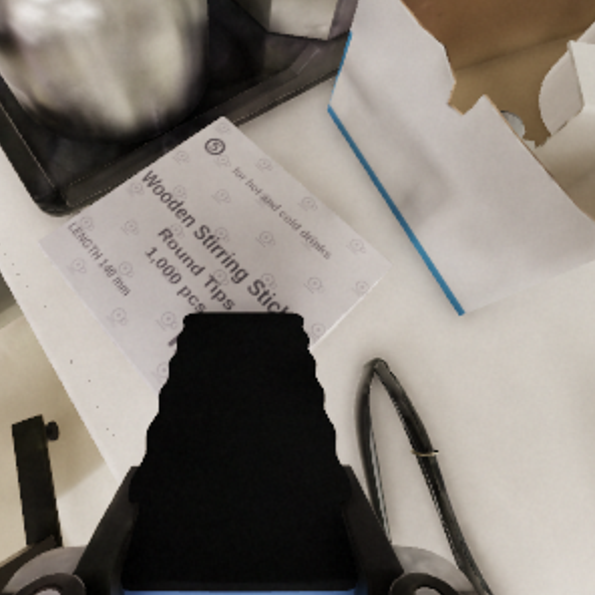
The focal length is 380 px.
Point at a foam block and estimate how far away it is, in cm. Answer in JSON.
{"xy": [232, 473], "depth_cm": 9.2}
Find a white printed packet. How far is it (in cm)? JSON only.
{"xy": [220, 238], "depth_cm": 21.7}
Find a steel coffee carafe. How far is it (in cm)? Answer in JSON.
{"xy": [77, 9], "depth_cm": 21.1}
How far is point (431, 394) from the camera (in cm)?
25.3
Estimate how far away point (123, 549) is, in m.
0.073
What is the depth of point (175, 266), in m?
0.209
